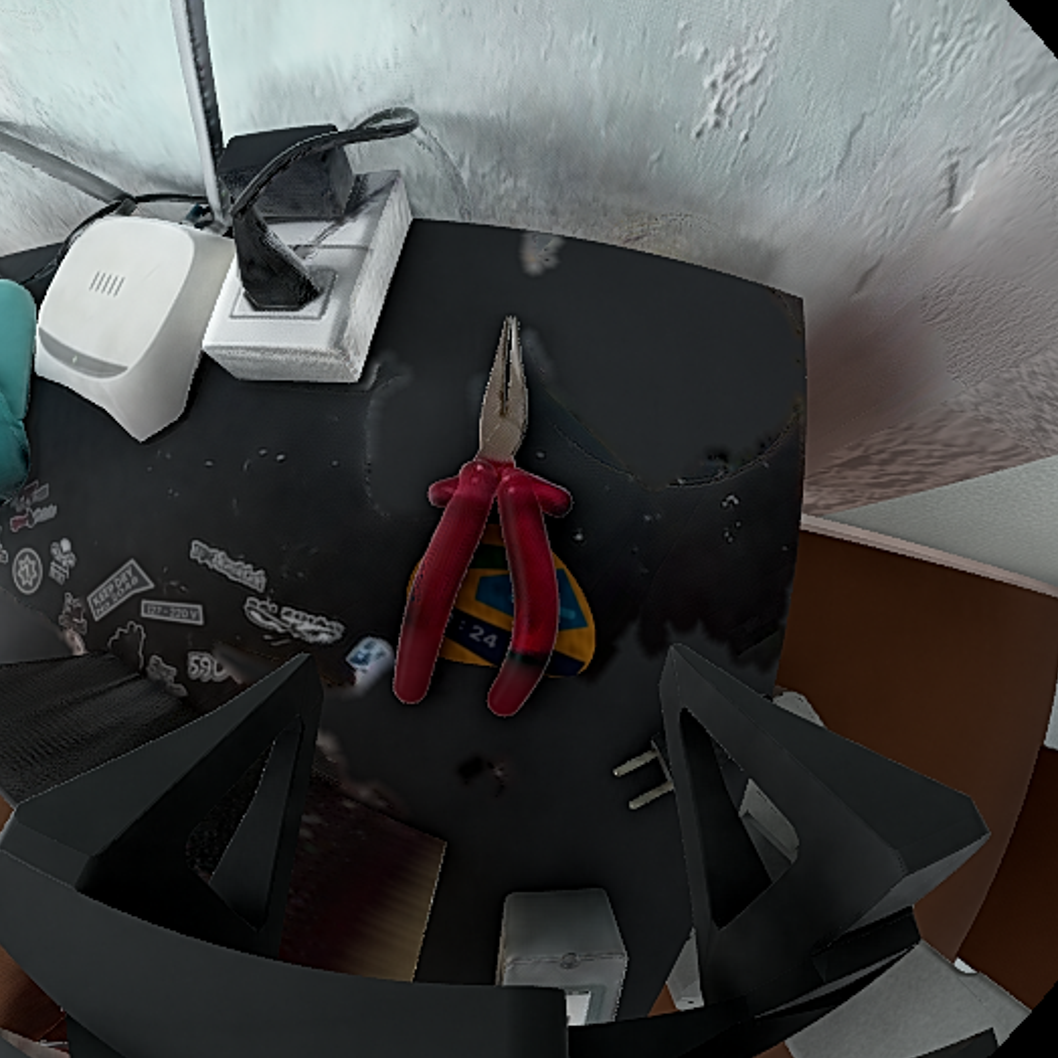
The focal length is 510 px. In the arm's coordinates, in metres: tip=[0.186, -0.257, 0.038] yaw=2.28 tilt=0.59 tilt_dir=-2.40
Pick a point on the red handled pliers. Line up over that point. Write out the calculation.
Red handled pliers: at (437, 585)
Where the gripper would land: (497, 629)
Error right in the image ≈ -0.024 m
Error up in the image ≈ 0.019 m
Image right, in the arm's axes = (cos(yaw), sin(yaw)) = (cos(2.28), sin(2.28)) = (-0.651, 0.759)
Image up, in the arm's axes = (-sin(yaw), cos(yaw)) = (-0.759, -0.651)
Move = error right × image right + error up × image up = -0.024 × (-0.651, 0.759) + 0.019 × (-0.759, -0.651) = (0.001, -0.031) m
Target = tip + move = (0.186, -0.257) + (0.001, -0.031) = (0.187, -0.288) m
Distance to move = √(0.001² + (-0.031)²) = 0.031 m
Lined up already (within 0.02 m)? 0.031 ≥ 0.02, so no
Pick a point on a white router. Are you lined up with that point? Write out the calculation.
White router: at (136, 340)
Where the gripper would land: (497, 629)
Error right in the image ≈ -0.190 m
Error up in the image ≈ 0.142 m
Image right, in the arm's axes = (cos(yaw), sin(yaw)) = (cos(2.28), sin(2.28)) = (-0.651, 0.759)
Image up, in the arm's axes = (-sin(yaw), cos(yaw)) = (-0.759, -0.651)
Move = error right × image right + error up × image up = -0.190 × (-0.651, 0.759) + 0.142 × (-0.759, -0.651) = (0.016, -0.237) m
Target = tip + move = (0.186, -0.257) + (0.016, -0.237) = (0.202, -0.494) m
Distance to move = √(0.016² + (-0.237)²) = 0.238 m
Lined up (within 0.02 m)? 0.238 ≥ 0.02, so no
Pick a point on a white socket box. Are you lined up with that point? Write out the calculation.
White socket box: at (353, 237)
Where the gripper would land: (497, 629)
Error right in the image ≈ -0.063 m
Error up in the image ≈ 0.170 m
Image right, in the arm's axes = (cos(yaw), sin(yaw)) = (cos(2.28), sin(2.28)) = (-0.651, 0.759)
Image up, in the arm's axes = (-sin(yaw), cos(yaw)) = (-0.759, -0.651)
Move = error right × image right + error up × image up = -0.063 × (-0.651, 0.759) + 0.170 × (-0.759, -0.651) = (-0.088, -0.158) m
Target = tip + move = (0.186, -0.257) + (-0.088, -0.158) = (0.098, -0.415) m
Distance to move = √((-0.088)² + (-0.158)²) = 0.181 m
Lined up (within 0.02 m)? 0.181 ≥ 0.02, so no
